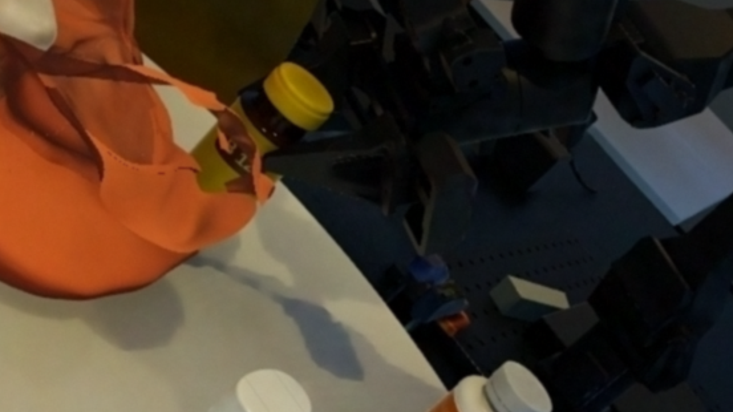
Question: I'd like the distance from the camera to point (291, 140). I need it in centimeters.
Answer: 77.2cm

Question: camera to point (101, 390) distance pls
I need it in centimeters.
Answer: 67.6cm

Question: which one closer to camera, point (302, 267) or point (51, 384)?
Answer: point (51, 384)

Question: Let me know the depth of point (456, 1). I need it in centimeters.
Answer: 74.4cm

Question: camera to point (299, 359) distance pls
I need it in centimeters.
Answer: 83.1cm

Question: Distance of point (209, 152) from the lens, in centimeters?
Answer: 77.6cm

